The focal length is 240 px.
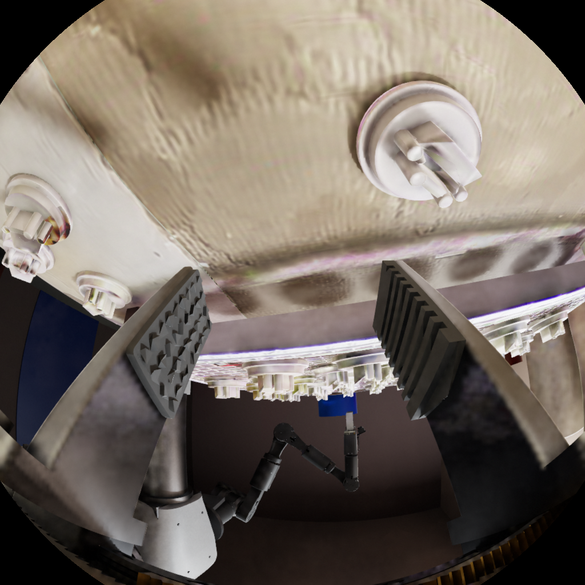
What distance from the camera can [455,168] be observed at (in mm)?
74

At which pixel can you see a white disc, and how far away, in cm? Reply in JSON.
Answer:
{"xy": [555, 318], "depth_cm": 15.3}

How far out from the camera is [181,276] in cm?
6.3

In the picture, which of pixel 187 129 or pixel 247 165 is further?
pixel 247 165

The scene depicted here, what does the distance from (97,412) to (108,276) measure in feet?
0.686

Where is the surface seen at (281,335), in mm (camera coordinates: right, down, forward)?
(-8, 32, 176)

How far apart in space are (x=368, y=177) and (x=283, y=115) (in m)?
0.050

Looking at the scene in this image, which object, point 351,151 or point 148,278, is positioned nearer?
point 351,151

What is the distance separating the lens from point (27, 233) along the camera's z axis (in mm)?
78

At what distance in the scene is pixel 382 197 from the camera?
0.406ft

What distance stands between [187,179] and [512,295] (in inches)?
9.39

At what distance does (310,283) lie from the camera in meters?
0.213

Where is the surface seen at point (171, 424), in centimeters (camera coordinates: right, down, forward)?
(-29.9, 32.7, 47.8)

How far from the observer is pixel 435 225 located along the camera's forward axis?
0.143 m

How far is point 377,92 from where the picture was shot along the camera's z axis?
6.9 cm

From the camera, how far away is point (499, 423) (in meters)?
0.022

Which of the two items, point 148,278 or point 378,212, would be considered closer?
point 378,212

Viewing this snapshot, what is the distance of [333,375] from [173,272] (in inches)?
8.40
